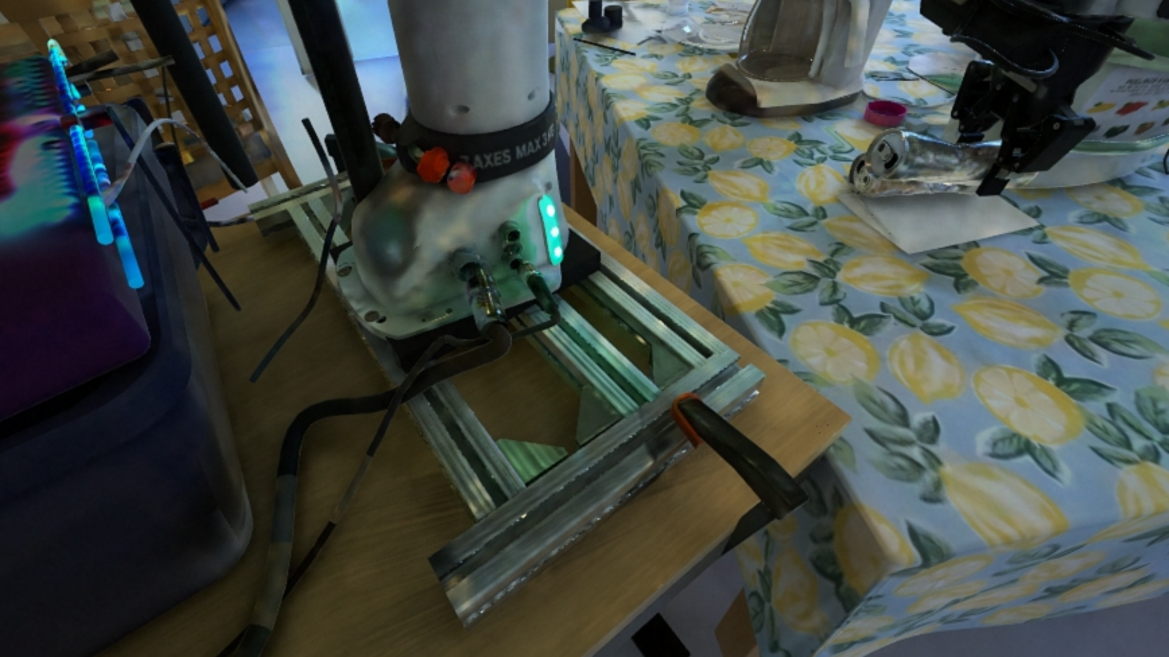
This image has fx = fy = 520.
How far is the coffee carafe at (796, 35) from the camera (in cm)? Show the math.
True span: about 17.7 cm
Opposite edges: (742, 36), (865, 34)
Apparent span = sqrt((865 - 742)^2 + (36 - 34)^2) = 123 px
Depth = focal length * true span / apparent span = 520 * 17.7 / 123 = 74.8 cm
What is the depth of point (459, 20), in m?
0.318
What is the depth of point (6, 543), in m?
0.223
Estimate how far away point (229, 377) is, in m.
0.471
